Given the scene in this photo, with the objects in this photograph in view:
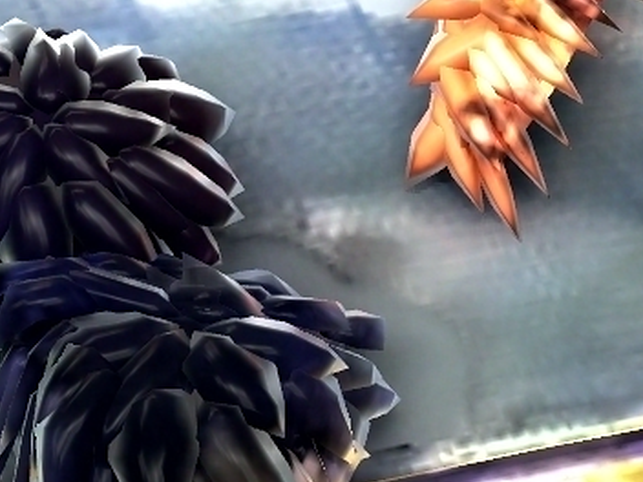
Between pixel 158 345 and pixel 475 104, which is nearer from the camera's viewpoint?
pixel 158 345

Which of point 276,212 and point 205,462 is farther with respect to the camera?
point 276,212

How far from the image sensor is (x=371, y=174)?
0.782 metres

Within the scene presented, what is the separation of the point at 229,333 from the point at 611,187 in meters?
0.093

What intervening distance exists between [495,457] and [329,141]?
70 millimetres

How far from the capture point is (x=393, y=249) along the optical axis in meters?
0.772

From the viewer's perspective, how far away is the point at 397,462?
2.443 feet

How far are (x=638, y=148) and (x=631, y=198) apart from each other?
1.1 centimetres

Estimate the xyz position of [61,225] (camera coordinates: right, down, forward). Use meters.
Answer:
(-0.041, -0.002, 0.739)

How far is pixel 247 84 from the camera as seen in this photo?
31.22 inches

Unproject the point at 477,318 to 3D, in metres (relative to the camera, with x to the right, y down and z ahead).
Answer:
(0.025, 0.013, 0.764)

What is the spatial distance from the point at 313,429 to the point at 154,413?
2.8 centimetres

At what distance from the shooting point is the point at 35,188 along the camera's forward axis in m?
0.739

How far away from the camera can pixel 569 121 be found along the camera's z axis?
0.791 meters

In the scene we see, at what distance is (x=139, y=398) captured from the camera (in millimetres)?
708

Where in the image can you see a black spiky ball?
(254,391)

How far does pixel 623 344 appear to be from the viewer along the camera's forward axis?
0.762m
